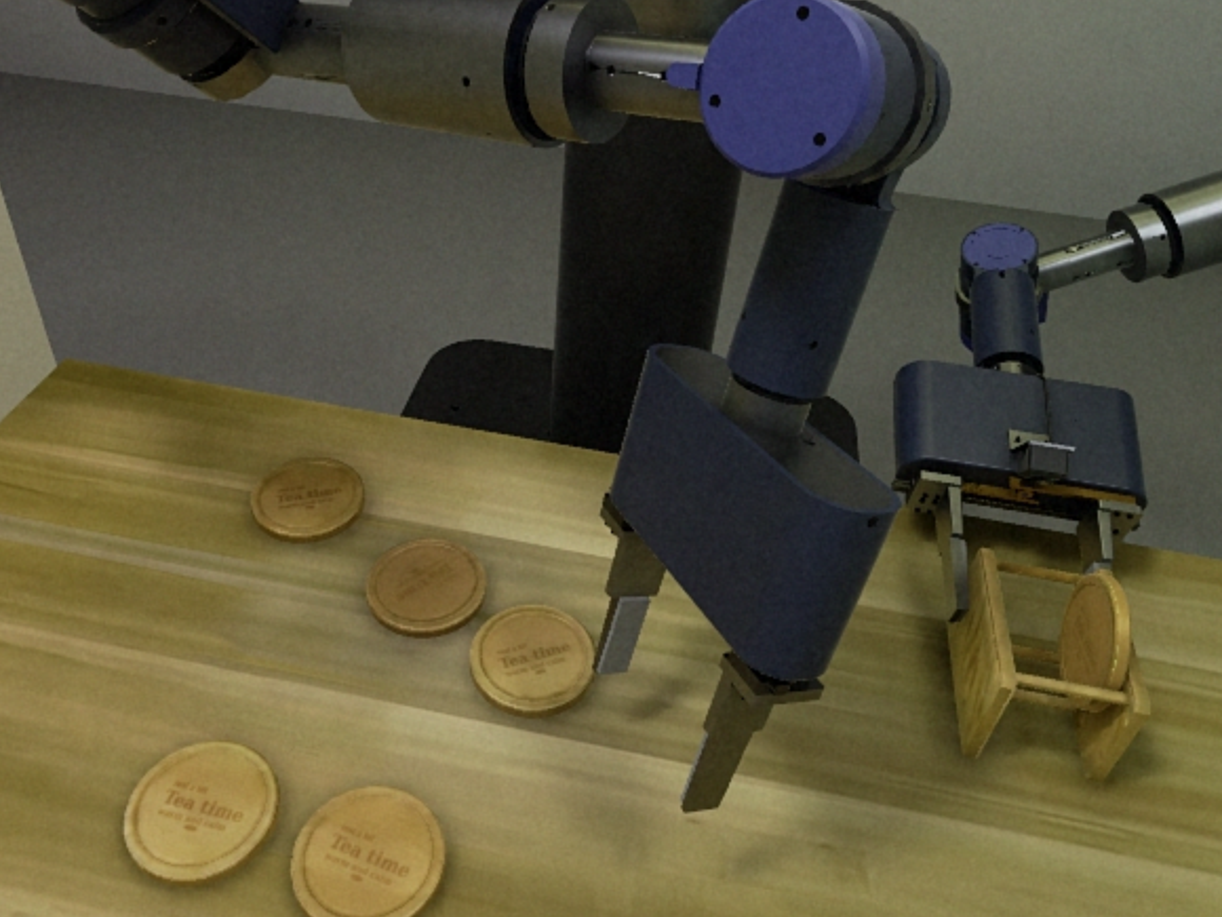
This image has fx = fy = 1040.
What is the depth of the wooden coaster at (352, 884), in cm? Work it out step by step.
Actual size ~ 7.6 cm
Edges: (291, 862), (446, 862)
Size in the image = 446 - 291 = 155 px
Distance from the camera = focal length * actual size / size in the image = 1040 * 7.6 / 155 = 51.0 cm
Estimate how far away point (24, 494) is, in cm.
70.6
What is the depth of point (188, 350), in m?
2.030
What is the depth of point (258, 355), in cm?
203.3
